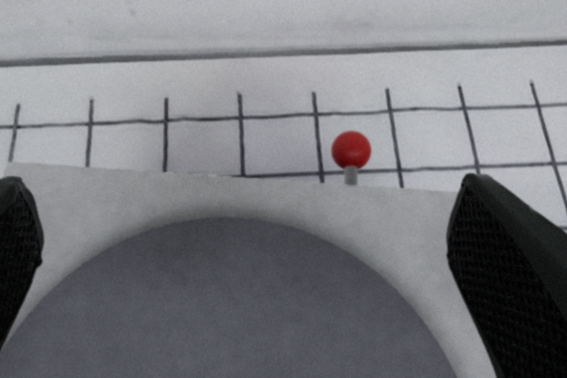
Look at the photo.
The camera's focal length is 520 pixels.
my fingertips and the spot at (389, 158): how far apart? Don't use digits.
twenty-one centimetres
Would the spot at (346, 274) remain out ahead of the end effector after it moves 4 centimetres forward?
no
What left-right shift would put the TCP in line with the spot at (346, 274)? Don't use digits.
right: three centimetres
